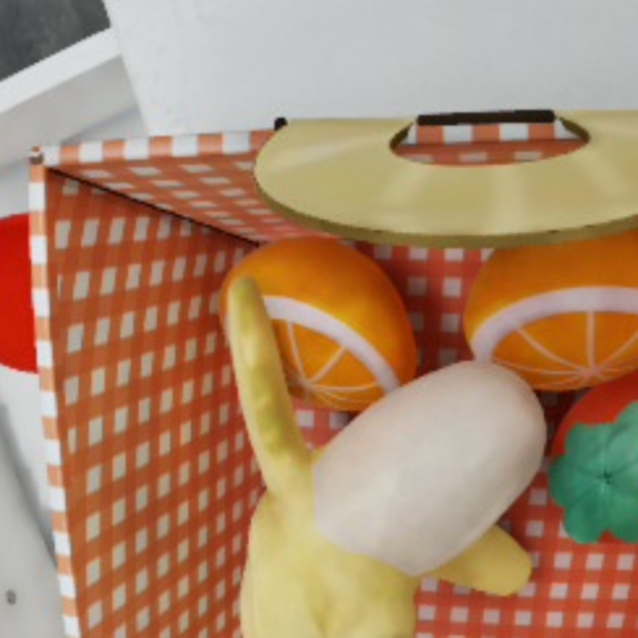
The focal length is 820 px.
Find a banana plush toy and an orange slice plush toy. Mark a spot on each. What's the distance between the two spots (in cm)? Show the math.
Banana plush toy: at (343, 628), depth ≈ 18.7 cm
Orange slice plush toy: at (328, 328), depth ≈ 19.6 cm
Difference across the image ≈ 7.4 cm
Depth difference = 19.6 − 18.7 = 0.9 cm
Distance = √(difference across the image² + depth difference²) = √(7.4² + 0.9²) = 7.5 cm
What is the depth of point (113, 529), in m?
0.183
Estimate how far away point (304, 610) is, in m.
0.192
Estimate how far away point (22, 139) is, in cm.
40.2
